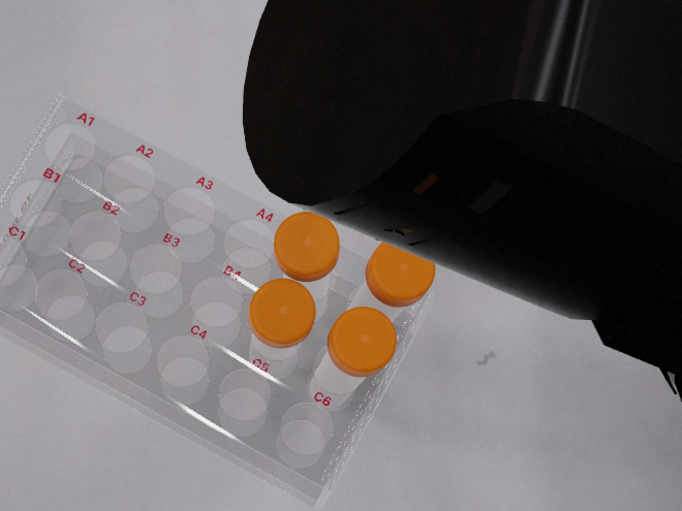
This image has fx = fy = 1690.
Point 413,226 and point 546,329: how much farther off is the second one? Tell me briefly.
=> That's about 41.4 centimeters.
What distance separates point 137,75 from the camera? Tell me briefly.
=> Its depth is about 67.1 centimeters.
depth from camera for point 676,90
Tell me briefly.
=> Its depth is about 22.6 centimeters.
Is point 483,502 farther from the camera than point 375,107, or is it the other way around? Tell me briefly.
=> Point 483,502 is the more distant one.
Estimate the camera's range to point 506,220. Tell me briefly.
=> I'd say 24.5 centimeters.
